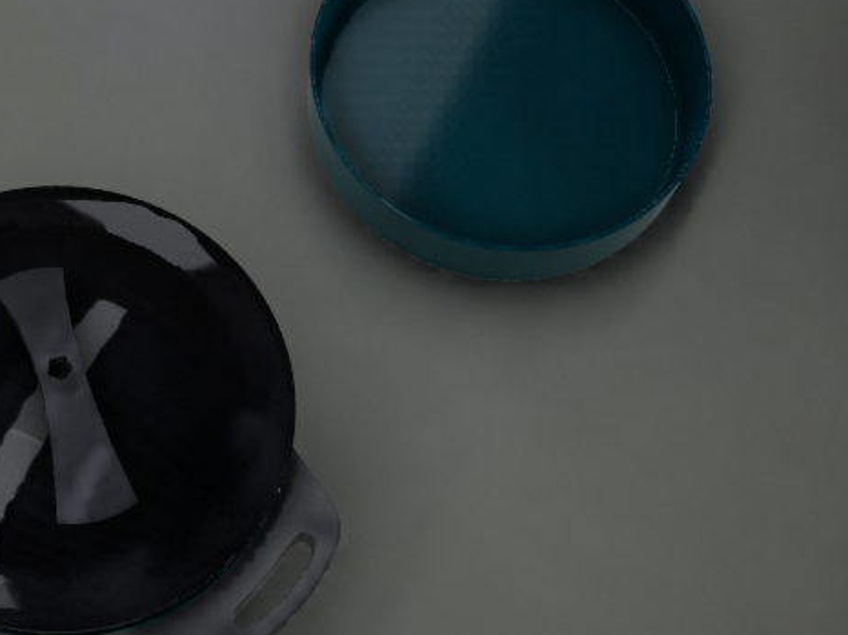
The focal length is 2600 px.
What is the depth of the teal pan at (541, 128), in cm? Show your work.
Actual span ≈ 11.5 cm
Edge pixels: (309, 113), (709, 113)
Span in pixels = 709 - 309 = 400 px
Depth = focal length · actual span / span in pixels = 2600 · 11.5 / 400 = 74.8 cm
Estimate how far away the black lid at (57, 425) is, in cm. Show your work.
Actual span ≈ 11.2 cm
Edge pixels: (57, 186), (57, 633)
Span in pixels = 633 - 186 = 447 px
Depth = focal length · actual span / span in pixels = 2600 · 11.2 / 447 = 65.1 cm
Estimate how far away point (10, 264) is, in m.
0.62
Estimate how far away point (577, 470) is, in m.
0.71
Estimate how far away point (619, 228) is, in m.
0.71
